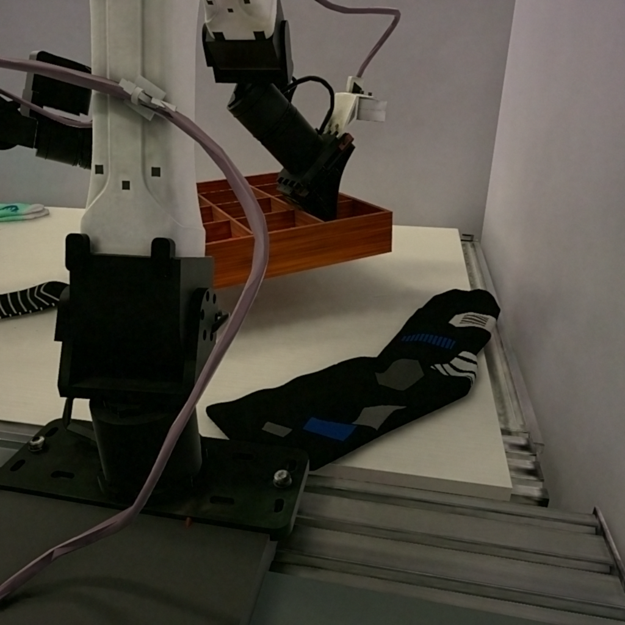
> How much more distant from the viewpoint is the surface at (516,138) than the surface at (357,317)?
about 0.111 m
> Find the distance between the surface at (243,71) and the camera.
about 0.559 m
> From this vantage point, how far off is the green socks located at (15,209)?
about 1.080 m
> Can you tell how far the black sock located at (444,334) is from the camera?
about 0.558 m
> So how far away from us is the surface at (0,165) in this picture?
about 1.151 m
